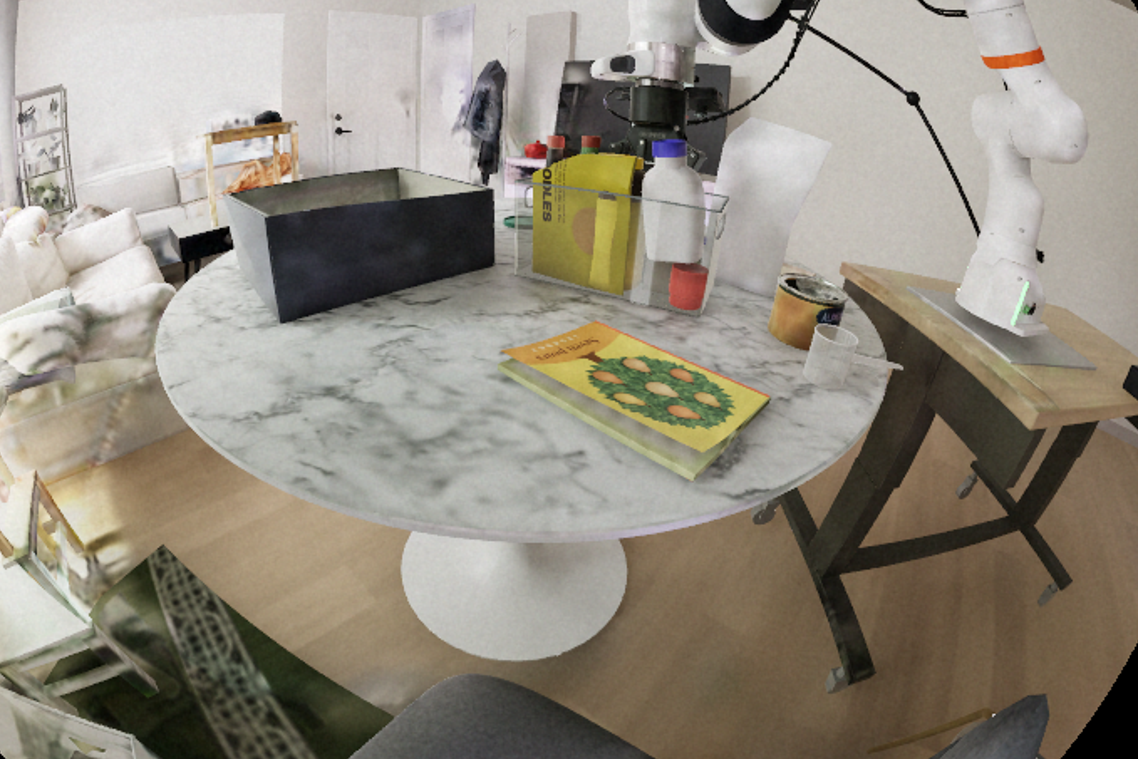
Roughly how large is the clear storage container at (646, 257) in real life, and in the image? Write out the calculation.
Real size: about 25.4 cm
Edges: (514, 220), (718, 257)
Size in the image = sqrt((718 - 514)^2 + (257 - 220)^2) = 207 px
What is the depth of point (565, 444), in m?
0.310
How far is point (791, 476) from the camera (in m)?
0.277
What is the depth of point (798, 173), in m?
0.523
